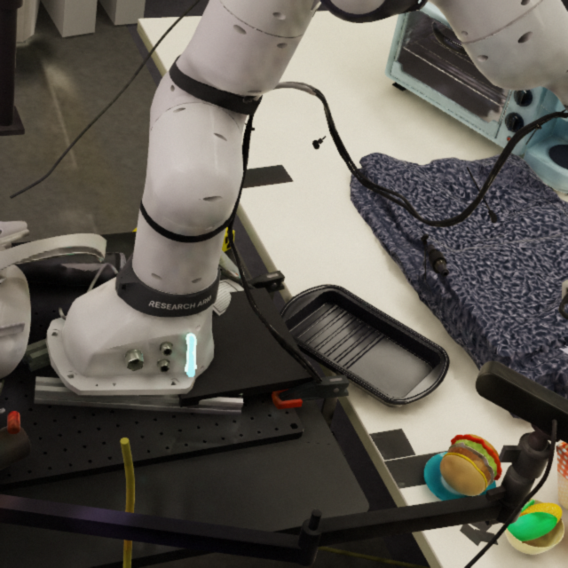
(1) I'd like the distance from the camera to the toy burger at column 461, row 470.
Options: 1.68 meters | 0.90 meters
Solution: 1.68 meters
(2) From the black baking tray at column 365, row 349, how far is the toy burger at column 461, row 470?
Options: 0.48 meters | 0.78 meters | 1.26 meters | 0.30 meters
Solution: 0.30 meters
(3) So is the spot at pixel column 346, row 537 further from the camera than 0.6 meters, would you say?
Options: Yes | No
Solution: Yes
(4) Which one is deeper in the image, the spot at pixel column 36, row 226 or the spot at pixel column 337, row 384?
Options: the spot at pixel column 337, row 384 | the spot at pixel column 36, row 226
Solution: the spot at pixel column 36, row 226
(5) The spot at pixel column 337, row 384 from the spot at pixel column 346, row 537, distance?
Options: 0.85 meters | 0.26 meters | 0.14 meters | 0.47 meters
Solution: 0.47 meters
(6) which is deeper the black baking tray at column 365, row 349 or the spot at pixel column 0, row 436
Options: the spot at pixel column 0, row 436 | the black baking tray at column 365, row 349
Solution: the black baking tray at column 365, row 349
